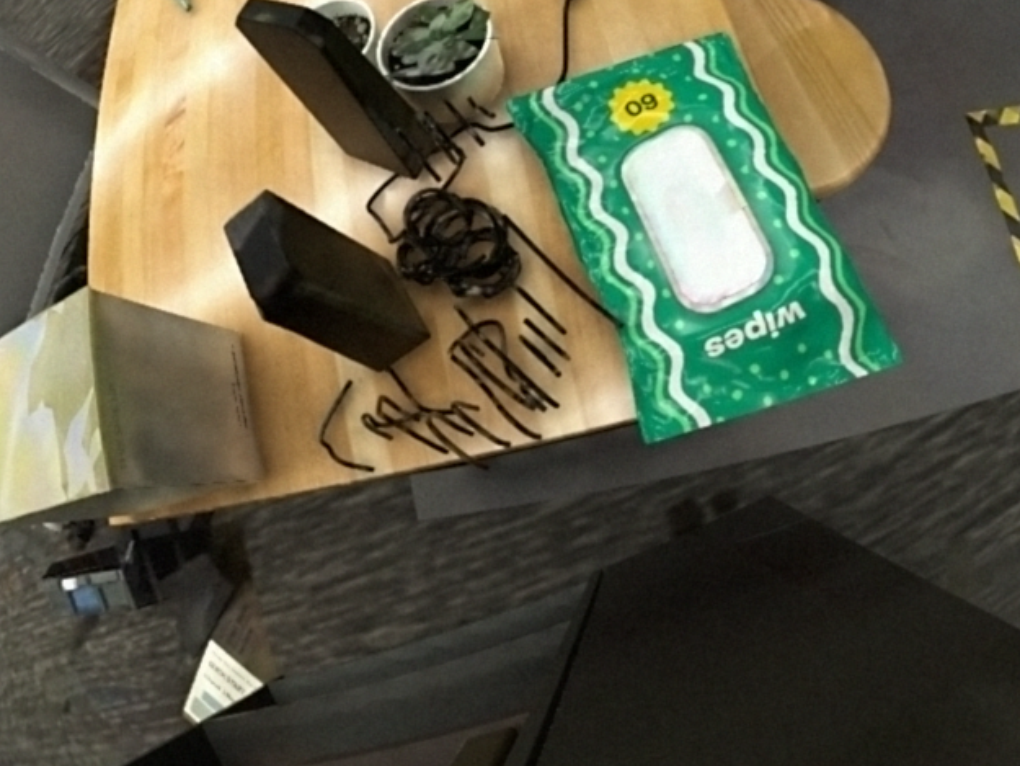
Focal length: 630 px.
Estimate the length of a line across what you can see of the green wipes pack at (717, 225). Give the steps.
Real size ~ 14.4 cm
Edge pixels: (589, 279), (809, 187)
Size in pixels = sqrt((809 - 589)**2 + (279 - 187)**2) = 238 px
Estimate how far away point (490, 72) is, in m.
0.40
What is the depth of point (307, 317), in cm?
29.6
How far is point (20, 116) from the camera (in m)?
1.06
